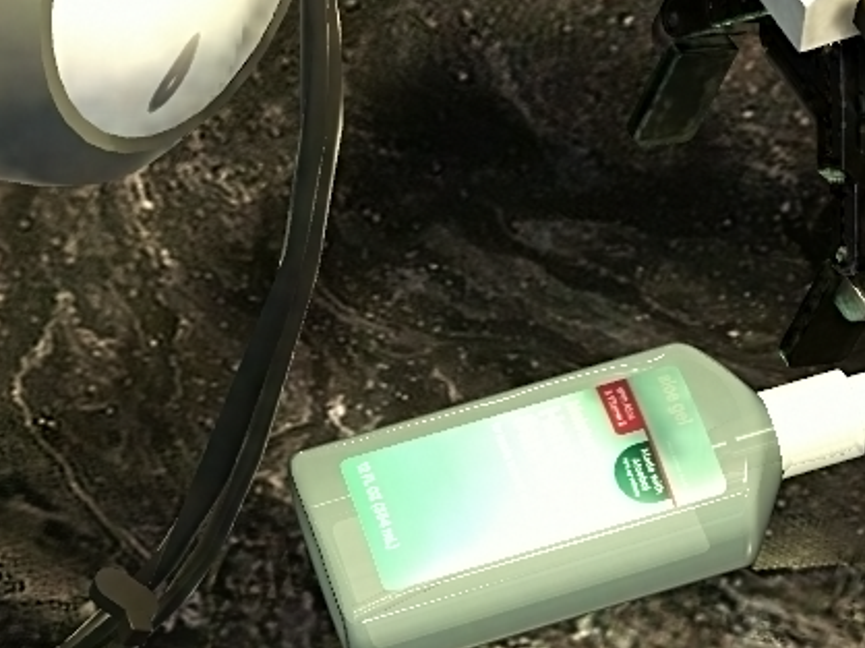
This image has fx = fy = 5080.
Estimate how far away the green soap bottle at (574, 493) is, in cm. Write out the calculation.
Actual span ~ 14.5 cm
Edges: (315, 571), (775, 433)
Apparent span = sqrt((775 - 315)**2 + (571 - 433)**2) = 480 px
Depth = focal length * actual span / apparent span = 5080 * 14.5 / 480 = 153.5 cm
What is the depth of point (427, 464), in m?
1.53
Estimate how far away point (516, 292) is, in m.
1.62
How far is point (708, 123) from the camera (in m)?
1.67
